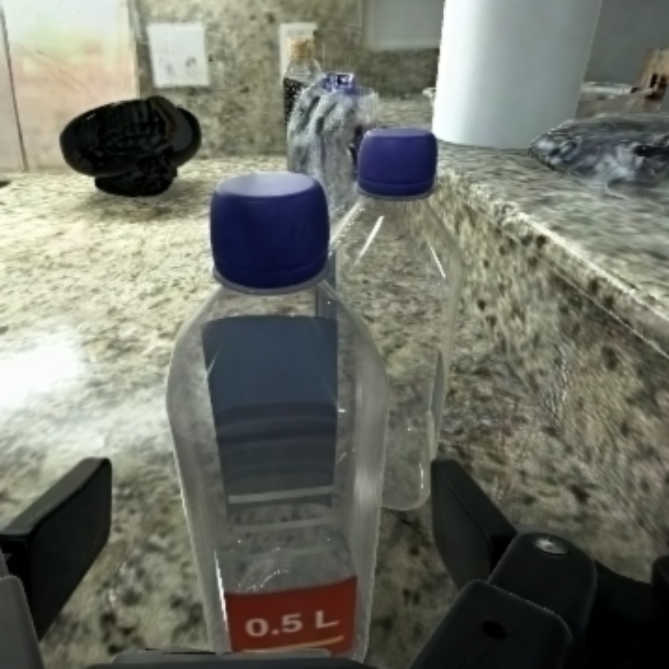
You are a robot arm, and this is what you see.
Q1. what is distance of the blue capped bottle near (256,431) to the camera
Don't use digits.
A1. One hundred six millimetres

Q2. Depth check: which is nearer the camera, the cutting board near (69,64) or the surface at (528,56)?
A2. The surface at (528,56)

Q3. Which is the more distant of the surface at (189,556) and the black pan near (136,136)?
A3. The black pan near (136,136)

